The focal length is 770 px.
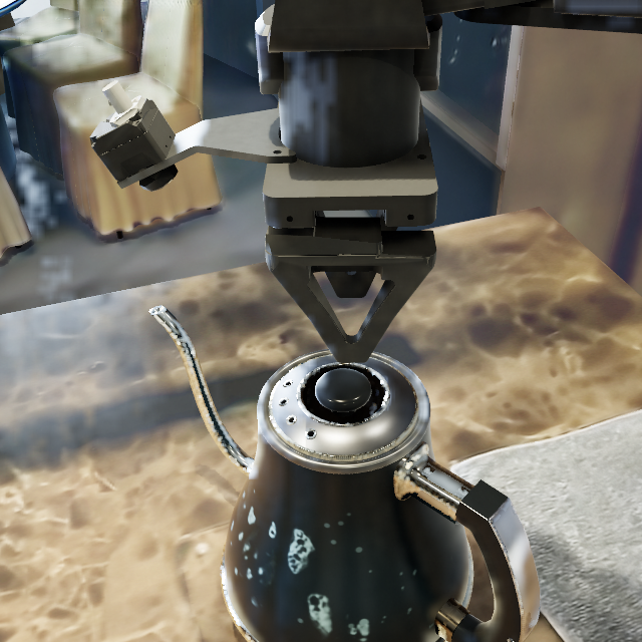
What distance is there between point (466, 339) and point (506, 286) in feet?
0.32

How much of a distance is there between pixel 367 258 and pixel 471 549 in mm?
307

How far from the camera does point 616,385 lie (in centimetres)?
65.6

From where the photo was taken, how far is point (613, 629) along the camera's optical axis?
479 millimetres

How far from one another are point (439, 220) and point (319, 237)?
6.695 feet

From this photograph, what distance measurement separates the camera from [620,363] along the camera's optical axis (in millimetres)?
678

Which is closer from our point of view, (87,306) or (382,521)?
(382,521)

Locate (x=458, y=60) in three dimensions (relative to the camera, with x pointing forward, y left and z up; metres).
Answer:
(2.050, -0.368, 0.695)

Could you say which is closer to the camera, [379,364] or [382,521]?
[382,521]

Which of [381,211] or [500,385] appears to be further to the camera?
[500,385]

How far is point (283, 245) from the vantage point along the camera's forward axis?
29.8 centimetres

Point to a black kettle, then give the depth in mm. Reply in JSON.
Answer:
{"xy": [354, 550], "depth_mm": 398}

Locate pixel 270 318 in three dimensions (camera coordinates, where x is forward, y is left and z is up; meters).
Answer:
(0.744, 0.049, 0.002)

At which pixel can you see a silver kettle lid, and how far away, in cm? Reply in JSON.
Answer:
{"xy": [340, 426], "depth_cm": 38.3}

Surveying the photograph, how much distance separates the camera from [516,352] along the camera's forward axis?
0.69m

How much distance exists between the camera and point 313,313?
33.3 centimetres

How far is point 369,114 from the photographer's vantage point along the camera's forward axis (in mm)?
285

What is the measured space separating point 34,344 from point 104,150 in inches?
18.03

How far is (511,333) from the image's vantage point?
28.16 inches
